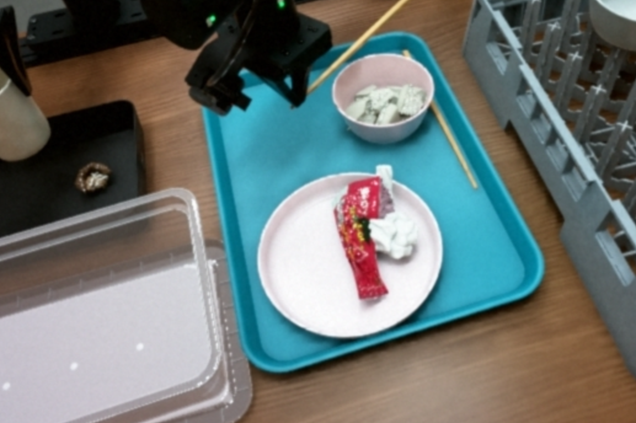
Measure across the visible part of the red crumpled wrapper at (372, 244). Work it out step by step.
True span ≈ 12.4 cm
Edges: (356, 180), (385, 294)
Apparent span = √((385 − 356)² + (294 − 180)²) = 118 px
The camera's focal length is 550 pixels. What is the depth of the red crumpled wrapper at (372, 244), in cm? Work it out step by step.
Depth = focal length × true span / apparent span = 550 × 12.4 / 118 = 57.8 cm
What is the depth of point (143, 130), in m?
0.690
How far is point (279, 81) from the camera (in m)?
0.535
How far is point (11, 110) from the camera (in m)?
0.529
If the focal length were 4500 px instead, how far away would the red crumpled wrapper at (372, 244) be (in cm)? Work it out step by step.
Depth = focal length × true span / apparent span = 4500 × 12.4 / 118 = 472.9 cm
